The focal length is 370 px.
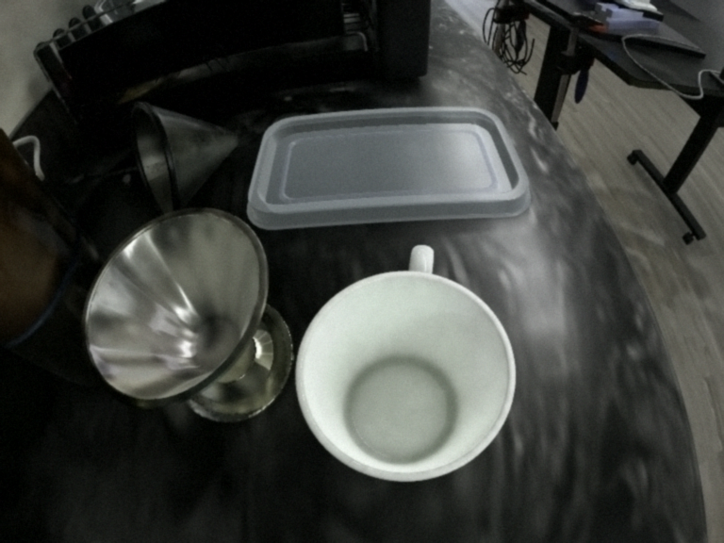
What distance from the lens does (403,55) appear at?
1.113 feet

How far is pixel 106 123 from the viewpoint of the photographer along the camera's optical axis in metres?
0.370

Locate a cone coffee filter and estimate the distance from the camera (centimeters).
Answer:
(180,140), 23.5 centimeters

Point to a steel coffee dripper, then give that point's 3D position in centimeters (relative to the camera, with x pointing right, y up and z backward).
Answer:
[177, 269], at (-10.5, 0.1, -19.0)

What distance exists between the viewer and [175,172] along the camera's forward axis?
0.226 meters

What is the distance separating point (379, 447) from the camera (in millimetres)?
183

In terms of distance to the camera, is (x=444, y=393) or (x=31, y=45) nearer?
(x=444, y=393)

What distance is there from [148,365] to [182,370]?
0.021 meters

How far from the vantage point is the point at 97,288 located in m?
0.158

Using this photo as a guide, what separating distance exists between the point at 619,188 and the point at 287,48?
1680mm

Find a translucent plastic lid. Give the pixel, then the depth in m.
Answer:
(380,178), 0.296 m

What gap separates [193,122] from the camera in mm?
256

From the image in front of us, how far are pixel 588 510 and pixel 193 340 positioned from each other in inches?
10.24

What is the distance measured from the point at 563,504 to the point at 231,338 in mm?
219

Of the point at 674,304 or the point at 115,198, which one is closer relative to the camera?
the point at 115,198

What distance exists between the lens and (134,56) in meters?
0.292

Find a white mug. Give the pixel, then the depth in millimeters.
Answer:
[397, 407], 194 millimeters

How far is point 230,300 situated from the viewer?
0.650 feet

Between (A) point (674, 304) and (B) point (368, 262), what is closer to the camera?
(B) point (368, 262)

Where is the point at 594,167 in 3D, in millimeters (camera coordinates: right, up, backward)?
(1153, 517, -1510)

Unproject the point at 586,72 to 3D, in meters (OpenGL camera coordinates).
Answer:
(0.467, 0.414, -0.580)
